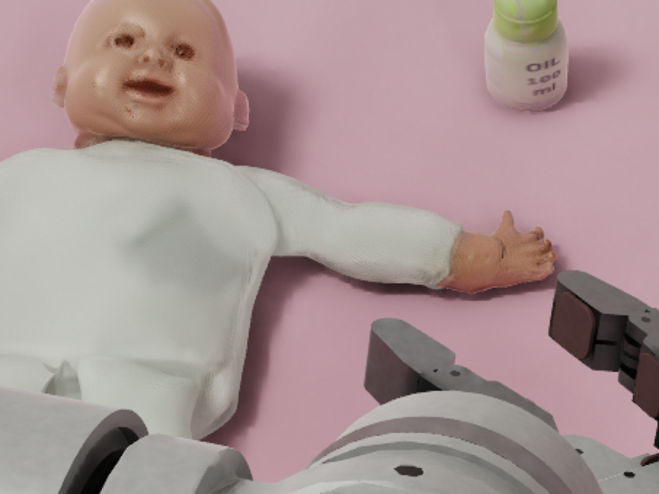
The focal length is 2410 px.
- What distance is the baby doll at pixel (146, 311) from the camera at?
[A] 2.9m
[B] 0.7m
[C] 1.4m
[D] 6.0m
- C
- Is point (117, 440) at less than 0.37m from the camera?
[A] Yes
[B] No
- B
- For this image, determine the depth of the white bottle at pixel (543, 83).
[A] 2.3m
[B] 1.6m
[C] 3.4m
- B
